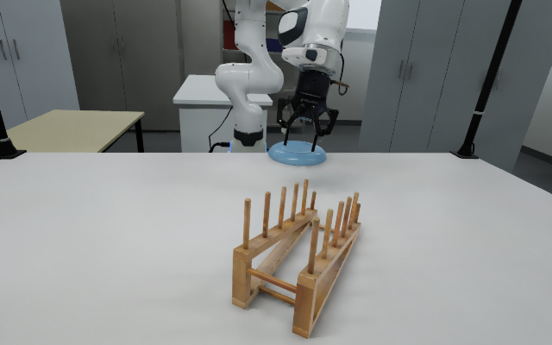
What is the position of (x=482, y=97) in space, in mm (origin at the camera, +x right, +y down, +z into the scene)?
(702, -254, 1093)

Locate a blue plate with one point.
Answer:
[301, 154]

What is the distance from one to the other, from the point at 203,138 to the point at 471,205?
158.5 centimetres

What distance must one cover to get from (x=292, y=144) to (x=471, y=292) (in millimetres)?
697

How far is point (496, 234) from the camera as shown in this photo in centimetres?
69.6

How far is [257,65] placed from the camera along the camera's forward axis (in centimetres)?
114.7

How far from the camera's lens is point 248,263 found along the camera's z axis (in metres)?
0.440

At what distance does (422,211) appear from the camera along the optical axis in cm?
77.1

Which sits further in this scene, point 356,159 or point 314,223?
point 356,159

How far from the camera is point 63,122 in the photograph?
1501 millimetres

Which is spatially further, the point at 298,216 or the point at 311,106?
the point at 311,106

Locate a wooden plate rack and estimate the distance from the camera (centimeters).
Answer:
[317, 273], 40.9 centimeters

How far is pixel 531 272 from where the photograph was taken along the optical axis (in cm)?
58.2

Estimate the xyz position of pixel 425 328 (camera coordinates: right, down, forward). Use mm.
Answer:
(212, 221, 456)

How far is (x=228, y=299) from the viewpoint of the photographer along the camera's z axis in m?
0.485

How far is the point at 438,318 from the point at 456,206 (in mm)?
416

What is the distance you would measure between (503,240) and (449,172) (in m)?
0.374

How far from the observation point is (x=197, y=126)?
2005 millimetres

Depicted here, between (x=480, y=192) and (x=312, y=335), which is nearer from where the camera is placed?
(x=312, y=335)
